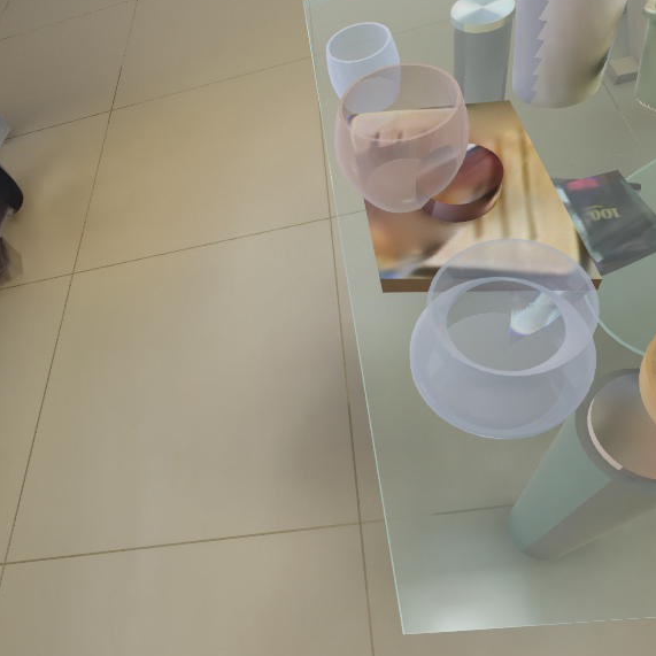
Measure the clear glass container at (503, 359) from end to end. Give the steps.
Real size ≈ 10.9 cm
Opposite edges: (497, 438), (510, 238)
Apparent size = √((510 − 497)² + (438 − 238)²) = 200 px
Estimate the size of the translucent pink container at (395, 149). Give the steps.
Real size ≈ 12.1 cm
Opposite edges: (369, 72), (452, 222)
Apparent size = √((452 − 369)² + (222 − 72)²) = 171 px
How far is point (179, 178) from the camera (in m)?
1.143
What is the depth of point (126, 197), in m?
1.153
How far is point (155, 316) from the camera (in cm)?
95.7
